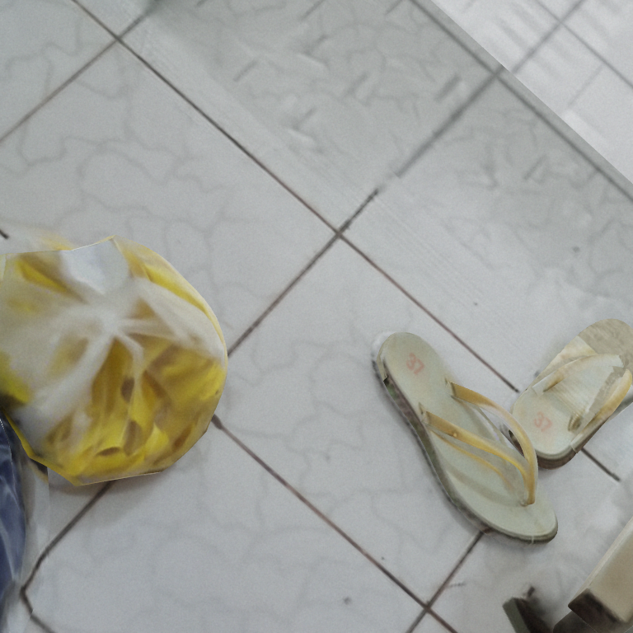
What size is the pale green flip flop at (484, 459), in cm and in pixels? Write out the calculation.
Actual size ≈ 26.0 cm
Edges: (411, 332), (535, 547)
Size in the image = sqrt((535 - 411)^2 + (547 - 332)^2) = 248 px
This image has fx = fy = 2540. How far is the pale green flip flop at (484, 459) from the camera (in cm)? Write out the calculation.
Distance = focal length * actual size / size in the image = 2540 * 26.0 / 248 = 266.3 cm
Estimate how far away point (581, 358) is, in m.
2.716
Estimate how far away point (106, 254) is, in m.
2.375
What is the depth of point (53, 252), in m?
2.368
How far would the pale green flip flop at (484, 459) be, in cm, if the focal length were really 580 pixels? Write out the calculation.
Distance = focal length * actual size / size in the image = 580 * 26.0 / 248 = 60.8 cm
